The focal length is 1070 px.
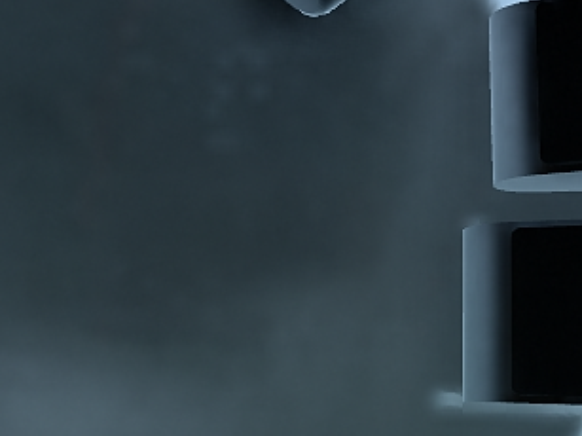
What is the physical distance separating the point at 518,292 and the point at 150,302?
5.9 cm

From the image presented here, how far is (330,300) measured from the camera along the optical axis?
0.587ft

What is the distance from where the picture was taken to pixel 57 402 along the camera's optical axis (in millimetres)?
162

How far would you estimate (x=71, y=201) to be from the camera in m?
0.159

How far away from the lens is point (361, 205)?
0.179 metres

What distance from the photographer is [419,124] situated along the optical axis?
7.14 inches

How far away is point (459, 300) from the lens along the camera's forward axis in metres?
0.189

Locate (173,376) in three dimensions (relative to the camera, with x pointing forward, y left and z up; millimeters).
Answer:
(169, 19, -25)

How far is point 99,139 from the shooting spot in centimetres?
15.9

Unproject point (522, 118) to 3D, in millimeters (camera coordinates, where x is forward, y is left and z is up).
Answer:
(140, -29, 13)

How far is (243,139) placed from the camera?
16.9 centimetres

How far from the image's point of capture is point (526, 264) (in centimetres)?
13.4

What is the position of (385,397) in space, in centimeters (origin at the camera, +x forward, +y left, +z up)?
(18.6, -1.6, -3.1)
